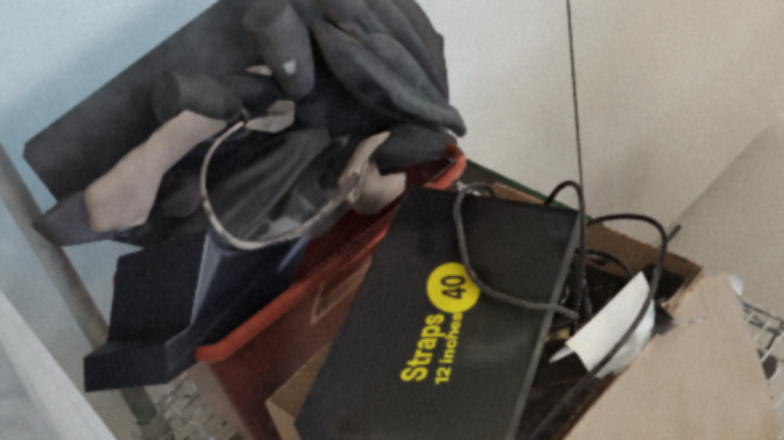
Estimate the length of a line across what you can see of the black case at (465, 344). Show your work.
True span ≈ 16.0 cm
Endpoints: (348, 307), (535, 367)
Span in pixels = √((535 - 348)² + (367 - 307)²) = 196 px
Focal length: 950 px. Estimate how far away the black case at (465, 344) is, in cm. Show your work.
Depth = focal length × true span / span in pixels = 950 × 16.0 / 196 = 77.6 cm
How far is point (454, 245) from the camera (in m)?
0.796
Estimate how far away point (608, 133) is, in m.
1.803
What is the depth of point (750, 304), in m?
1.035
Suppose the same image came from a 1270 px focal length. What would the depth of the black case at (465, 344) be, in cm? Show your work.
Depth = focal length × true span / span in pixels = 1270 × 16.0 / 196 = 103.7 cm
